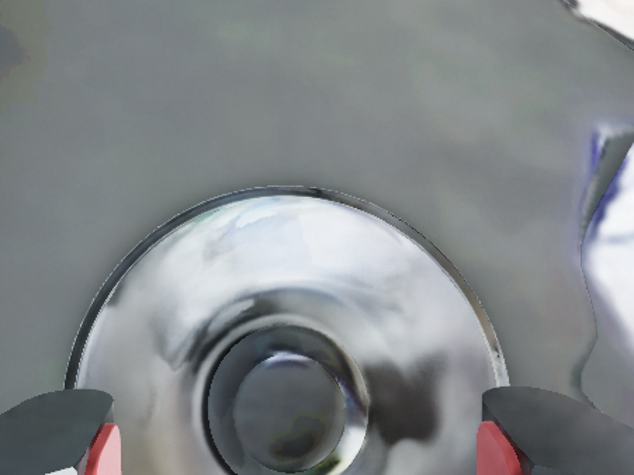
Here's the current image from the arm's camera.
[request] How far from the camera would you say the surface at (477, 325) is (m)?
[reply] approximately 0.245 metres
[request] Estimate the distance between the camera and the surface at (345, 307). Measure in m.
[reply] approximately 0.234 metres
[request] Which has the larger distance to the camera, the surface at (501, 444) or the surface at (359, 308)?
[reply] the surface at (359, 308)
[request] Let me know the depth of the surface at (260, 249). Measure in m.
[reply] approximately 0.238 metres
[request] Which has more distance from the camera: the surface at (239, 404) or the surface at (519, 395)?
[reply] the surface at (239, 404)
